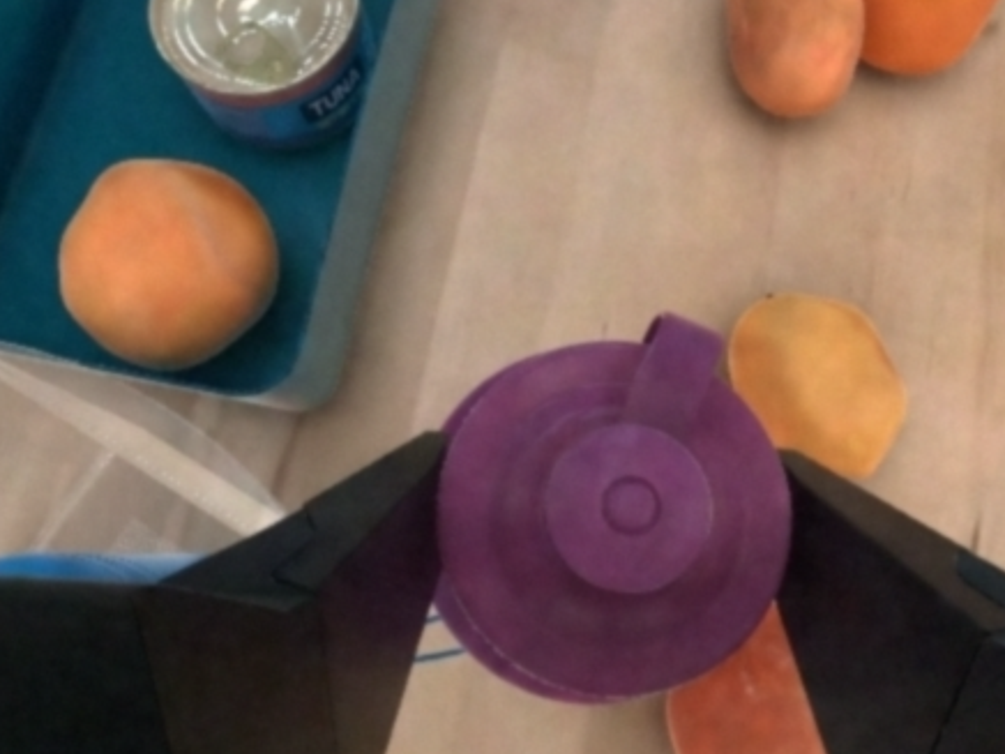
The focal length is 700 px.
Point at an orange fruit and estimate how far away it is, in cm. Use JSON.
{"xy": [192, 264], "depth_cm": 24.3}
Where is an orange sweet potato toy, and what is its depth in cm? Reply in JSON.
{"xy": [819, 10], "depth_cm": 27.9}
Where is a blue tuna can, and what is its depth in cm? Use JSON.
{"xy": [310, 49], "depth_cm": 28.7}
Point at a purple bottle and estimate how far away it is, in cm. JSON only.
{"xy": [658, 390], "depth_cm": 8.5}
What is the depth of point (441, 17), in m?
0.341
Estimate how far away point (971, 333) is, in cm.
30.4
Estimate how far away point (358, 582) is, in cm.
7.0
